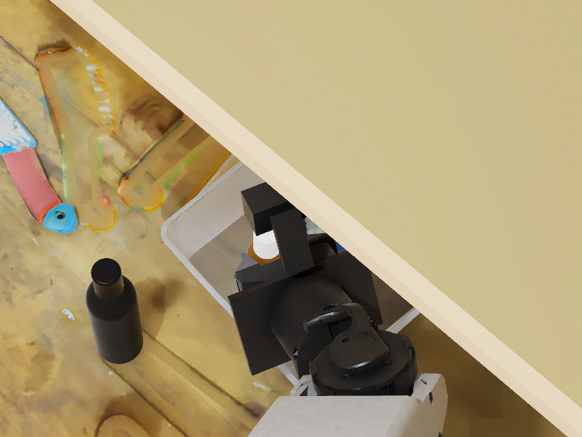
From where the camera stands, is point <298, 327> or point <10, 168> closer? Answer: Point <298, 327>
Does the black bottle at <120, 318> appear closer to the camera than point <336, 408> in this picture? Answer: No
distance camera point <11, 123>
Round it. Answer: 117 cm
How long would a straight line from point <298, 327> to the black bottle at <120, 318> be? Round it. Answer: 15 cm
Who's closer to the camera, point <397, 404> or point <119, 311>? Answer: Point <397, 404>
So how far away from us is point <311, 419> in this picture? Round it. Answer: 83 cm
